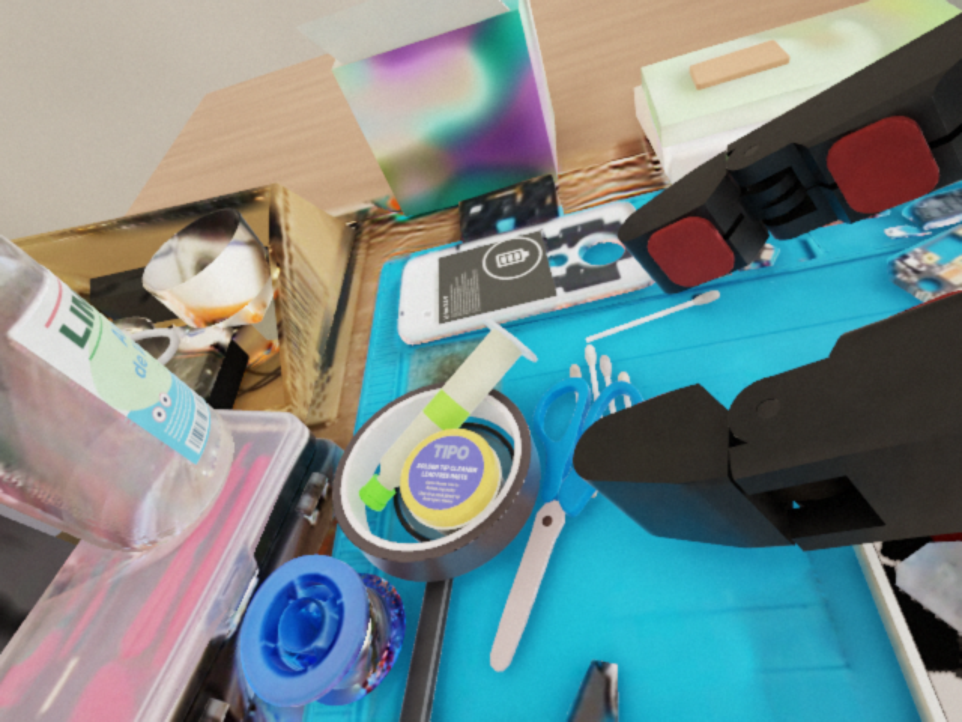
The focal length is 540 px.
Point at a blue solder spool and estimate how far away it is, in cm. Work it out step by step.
Position in the image: (361, 627)
Edges: (242, 630), (404, 630)
Size in the image = 404 - 242 = 162 px
True size ≈ 6.3 cm
Distance = focal length × true size / size in the image = 540 × 6.3 / 162 = 21.0 cm
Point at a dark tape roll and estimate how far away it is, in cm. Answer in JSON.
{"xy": [397, 418], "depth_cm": 27.3}
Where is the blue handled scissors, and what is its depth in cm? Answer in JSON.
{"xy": [562, 492], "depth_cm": 23.0}
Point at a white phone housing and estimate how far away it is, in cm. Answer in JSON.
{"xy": [438, 298], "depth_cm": 32.9}
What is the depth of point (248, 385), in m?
0.346
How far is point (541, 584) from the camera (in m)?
0.220
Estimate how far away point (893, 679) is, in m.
0.171
